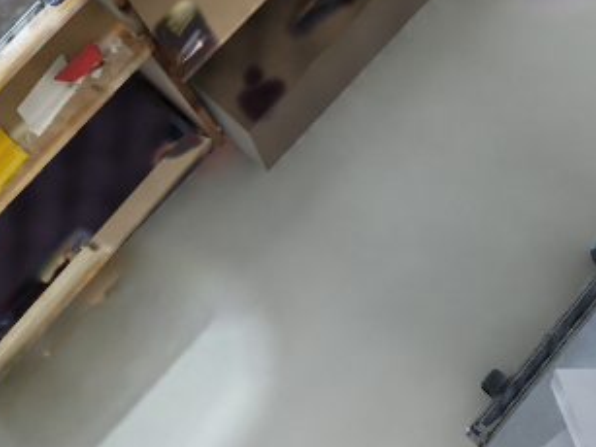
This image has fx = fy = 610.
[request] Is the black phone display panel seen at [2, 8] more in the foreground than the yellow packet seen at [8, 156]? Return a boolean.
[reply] True
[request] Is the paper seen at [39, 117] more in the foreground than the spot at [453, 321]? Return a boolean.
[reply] True
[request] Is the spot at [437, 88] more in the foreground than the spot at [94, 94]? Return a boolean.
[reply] False
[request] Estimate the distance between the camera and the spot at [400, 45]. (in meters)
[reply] Around 1.38 metres
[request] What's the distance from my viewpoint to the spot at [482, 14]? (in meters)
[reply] Around 1.37 metres
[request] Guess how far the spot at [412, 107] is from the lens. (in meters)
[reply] Around 1.35 metres
